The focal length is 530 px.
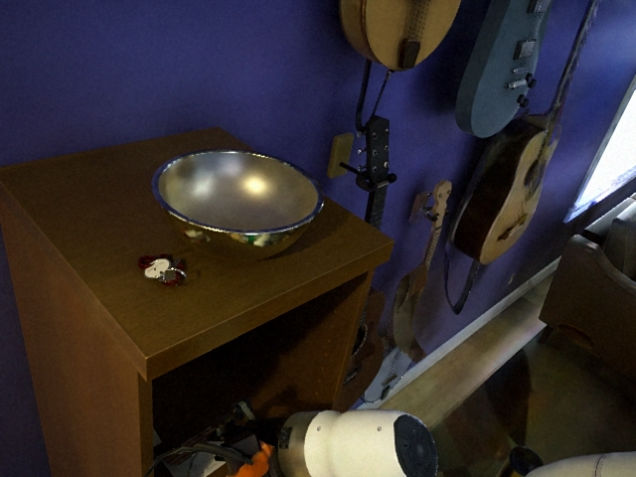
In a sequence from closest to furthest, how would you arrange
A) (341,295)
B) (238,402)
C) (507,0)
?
(238,402), (341,295), (507,0)

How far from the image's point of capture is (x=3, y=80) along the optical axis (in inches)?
26.55

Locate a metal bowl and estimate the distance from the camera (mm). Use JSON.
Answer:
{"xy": [257, 205], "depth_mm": 707}

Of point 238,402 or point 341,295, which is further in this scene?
point 341,295

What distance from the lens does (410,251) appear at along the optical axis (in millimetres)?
1811

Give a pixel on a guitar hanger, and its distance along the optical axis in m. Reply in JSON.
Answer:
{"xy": [345, 148], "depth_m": 1.215}

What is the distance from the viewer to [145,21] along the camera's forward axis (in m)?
0.764

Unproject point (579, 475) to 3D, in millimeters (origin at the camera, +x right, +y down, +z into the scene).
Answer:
(217, 197, 439)

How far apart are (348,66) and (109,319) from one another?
78.4cm

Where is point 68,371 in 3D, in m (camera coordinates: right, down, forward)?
(-0.339, 0.180, 0.719)

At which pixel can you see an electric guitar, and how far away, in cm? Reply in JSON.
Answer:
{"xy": [486, 74], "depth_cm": 121.7}

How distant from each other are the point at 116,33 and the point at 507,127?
1210 mm

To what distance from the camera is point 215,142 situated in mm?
882

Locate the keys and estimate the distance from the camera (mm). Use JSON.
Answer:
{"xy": [168, 277], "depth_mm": 566}

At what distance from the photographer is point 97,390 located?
0.637 metres

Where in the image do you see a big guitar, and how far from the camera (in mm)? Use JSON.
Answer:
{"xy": [526, 142], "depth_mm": 1549}

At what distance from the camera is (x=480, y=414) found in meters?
2.389

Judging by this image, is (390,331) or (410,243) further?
(410,243)

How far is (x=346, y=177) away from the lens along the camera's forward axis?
1315 millimetres

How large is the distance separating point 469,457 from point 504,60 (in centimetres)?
164.2

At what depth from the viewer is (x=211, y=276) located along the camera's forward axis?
0.594 meters

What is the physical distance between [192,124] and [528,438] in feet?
6.911
